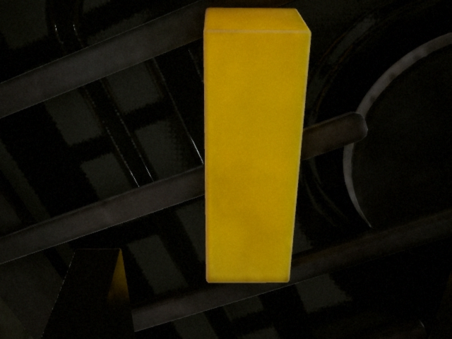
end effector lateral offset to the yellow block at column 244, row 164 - left by 0.4 centimeters
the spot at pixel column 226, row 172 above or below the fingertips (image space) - above
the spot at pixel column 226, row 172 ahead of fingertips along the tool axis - 6.1 centimeters
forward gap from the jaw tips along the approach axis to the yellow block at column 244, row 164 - 6.1 centimeters
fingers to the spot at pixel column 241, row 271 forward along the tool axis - 5.8 centimeters
